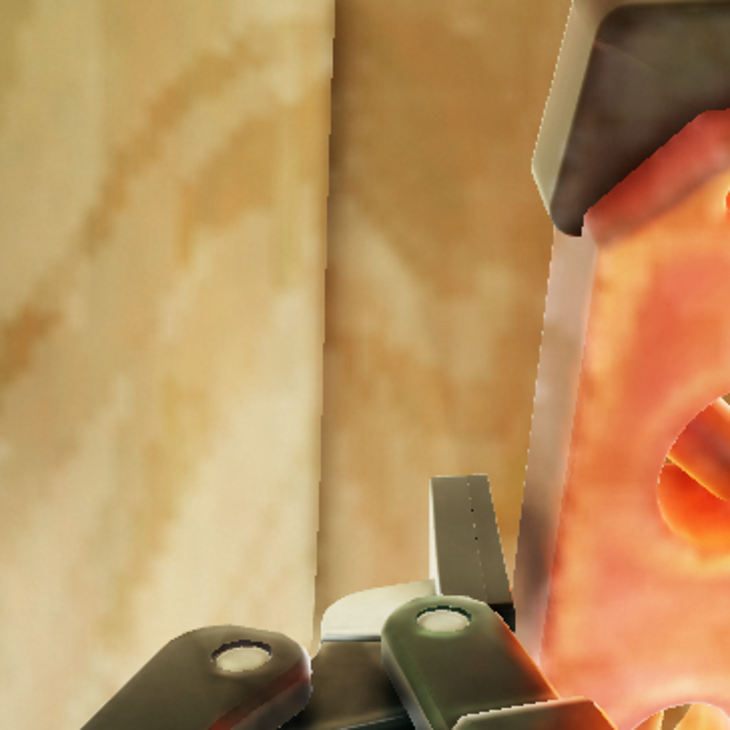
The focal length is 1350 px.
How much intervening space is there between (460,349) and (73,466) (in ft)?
0.307

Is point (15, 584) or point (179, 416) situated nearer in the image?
point (15, 584)

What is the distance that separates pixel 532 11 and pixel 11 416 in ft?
0.391

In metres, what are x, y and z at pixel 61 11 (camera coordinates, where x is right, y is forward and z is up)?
(-0.030, 0.139, 0.035)

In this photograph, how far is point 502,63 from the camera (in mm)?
221

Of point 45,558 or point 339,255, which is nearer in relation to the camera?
point 45,558

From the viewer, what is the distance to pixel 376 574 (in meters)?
0.244

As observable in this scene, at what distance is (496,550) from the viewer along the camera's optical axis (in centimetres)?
14.4

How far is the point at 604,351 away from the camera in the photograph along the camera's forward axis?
134 mm

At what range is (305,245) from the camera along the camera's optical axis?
0.730 ft

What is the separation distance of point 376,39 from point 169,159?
65 mm

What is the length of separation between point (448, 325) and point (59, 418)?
0.096 m

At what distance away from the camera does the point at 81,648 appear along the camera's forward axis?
0.157 metres

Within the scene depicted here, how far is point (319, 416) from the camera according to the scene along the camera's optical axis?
240 millimetres

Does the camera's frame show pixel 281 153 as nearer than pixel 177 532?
No

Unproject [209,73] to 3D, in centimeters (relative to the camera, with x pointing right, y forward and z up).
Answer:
(-2.0, 17.8, 3.7)

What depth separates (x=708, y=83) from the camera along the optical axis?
125 mm
